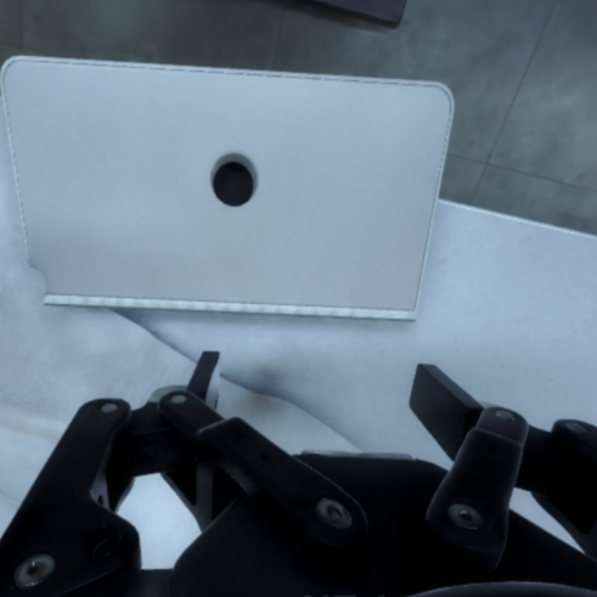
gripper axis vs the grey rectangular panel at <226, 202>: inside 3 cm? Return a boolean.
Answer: False
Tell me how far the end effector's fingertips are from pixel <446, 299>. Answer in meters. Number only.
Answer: 0.088
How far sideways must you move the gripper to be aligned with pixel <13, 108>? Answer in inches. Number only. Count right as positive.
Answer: -4.7
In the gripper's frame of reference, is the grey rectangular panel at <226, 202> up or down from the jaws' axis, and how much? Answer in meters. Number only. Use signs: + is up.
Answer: 0.071
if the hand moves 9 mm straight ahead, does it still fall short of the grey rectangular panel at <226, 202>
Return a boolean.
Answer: True
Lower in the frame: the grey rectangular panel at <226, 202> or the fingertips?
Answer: The fingertips
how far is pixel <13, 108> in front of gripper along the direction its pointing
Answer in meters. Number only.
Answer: 0.009
